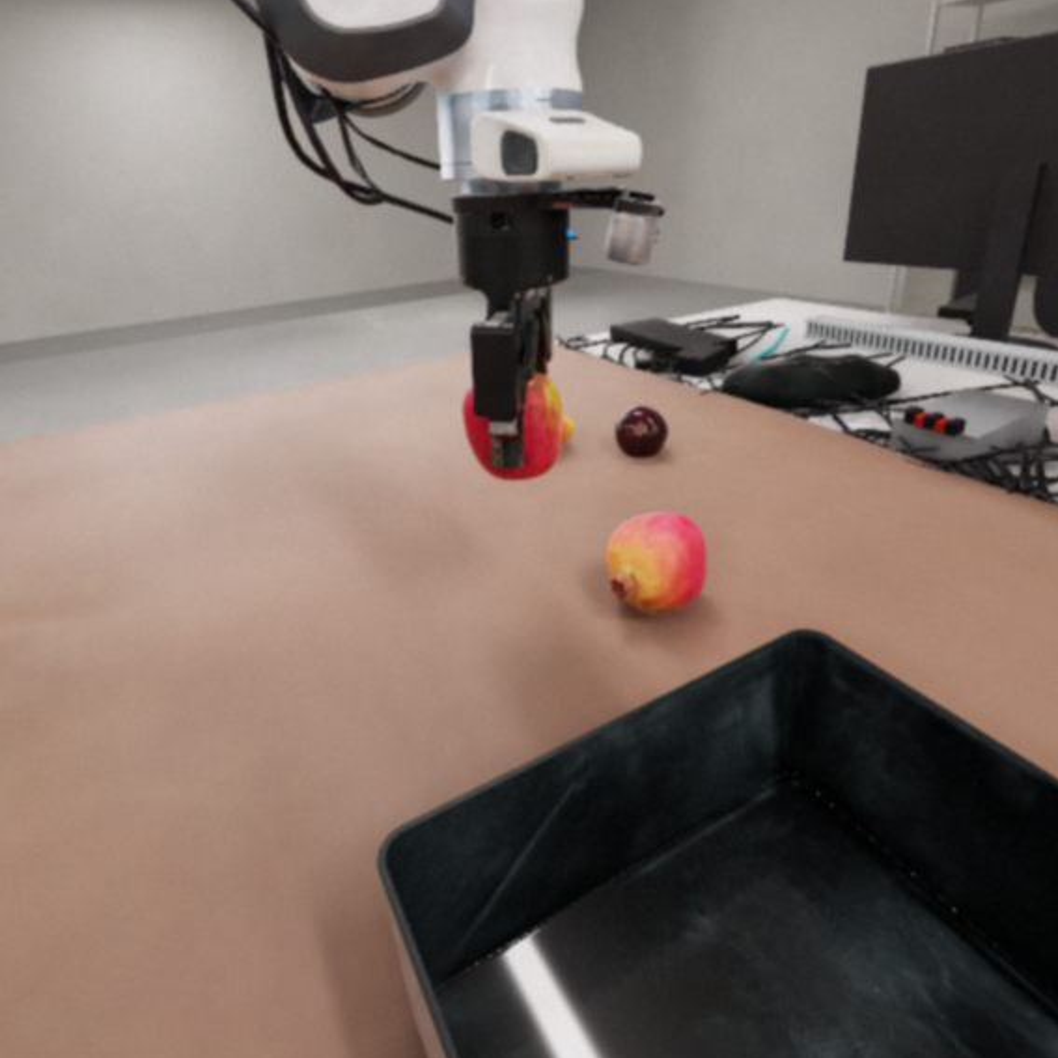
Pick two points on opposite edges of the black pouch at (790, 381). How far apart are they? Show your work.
Actual span ≈ 24.9 cm
Opposite edges: (722, 381), (901, 381)
Span in the image = 901 - 722 = 179 px
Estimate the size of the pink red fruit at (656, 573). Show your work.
Actual span ≈ 7.5 cm
Opposite edges: (656, 513), (656, 613)
Span in the image = 613 - 513 = 100 px
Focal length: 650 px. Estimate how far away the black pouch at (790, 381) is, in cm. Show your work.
Depth = focal length * actual span / span in the image = 650 * 24.9 / 179 = 90.4 cm
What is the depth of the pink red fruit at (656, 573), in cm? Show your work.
Depth = focal length * actual span / span in the image = 650 * 7.5 / 100 = 48.8 cm
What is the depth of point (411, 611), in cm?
54.0
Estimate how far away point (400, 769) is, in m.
0.394
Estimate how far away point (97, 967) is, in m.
0.304
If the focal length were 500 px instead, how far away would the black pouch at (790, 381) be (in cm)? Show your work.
Depth = focal length * actual span / span in the image = 500 * 24.9 / 179 = 69.6 cm
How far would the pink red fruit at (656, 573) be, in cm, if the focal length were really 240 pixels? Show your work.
Depth = focal length * actual span / span in the image = 240 * 7.5 / 100 = 18.0 cm
